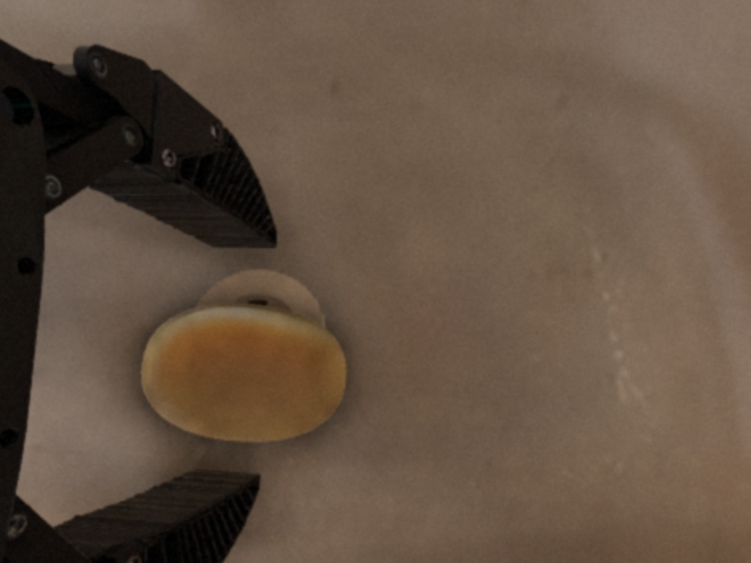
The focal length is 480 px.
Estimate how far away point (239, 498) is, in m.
0.160
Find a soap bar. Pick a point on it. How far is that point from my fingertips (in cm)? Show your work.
Where the fingertips would meet: at (250, 358), depth ≈ 19.1 cm
Soap bar: at (237, 393), depth ≈ 18.4 cm
Forward = object depth - fingertip depth = 18.4 - 19.1 = -0.7 cm
Right of the fingertips ≈ -0.2 cm
Down from the fingertips ≈ 1.3 cm
Straight-line distance = sqrt(forward^2 + right^2 + down^2) = sqrt((-0.7)^2 + (-0.2)^2 + 1.3^2) = 1.5 cm
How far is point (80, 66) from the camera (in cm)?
9.5
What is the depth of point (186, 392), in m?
0.182
